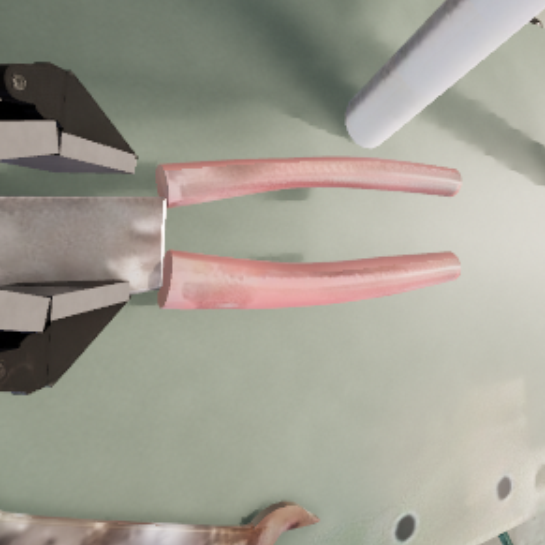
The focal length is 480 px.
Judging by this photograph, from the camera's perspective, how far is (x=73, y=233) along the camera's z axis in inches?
6.27

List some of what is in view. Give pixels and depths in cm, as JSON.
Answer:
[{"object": "red handled pliers", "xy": [23, 251], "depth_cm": 15.4}]

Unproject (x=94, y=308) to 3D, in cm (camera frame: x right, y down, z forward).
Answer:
(-4.9, 0.8, 14.6)

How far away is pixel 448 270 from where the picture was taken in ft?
0.734

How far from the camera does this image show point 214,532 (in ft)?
0.805

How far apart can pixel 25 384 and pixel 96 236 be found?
53mm

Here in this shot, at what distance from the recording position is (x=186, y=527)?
24.0cm

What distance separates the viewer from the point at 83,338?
0.143 m

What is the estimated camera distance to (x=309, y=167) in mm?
189

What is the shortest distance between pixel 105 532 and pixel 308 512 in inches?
3.89

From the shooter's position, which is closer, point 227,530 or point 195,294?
point 195,294

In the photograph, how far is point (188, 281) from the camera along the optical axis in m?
0.170

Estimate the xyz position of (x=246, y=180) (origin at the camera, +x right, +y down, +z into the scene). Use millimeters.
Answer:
(-10, -35, 178)

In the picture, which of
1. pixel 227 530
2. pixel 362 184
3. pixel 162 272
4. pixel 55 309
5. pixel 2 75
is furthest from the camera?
pixel 227 530

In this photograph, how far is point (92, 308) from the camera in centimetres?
14.5

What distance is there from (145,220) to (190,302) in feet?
0.105

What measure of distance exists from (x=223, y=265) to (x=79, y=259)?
1.81 inches

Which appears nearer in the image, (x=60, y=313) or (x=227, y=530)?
(x=60, y=313)
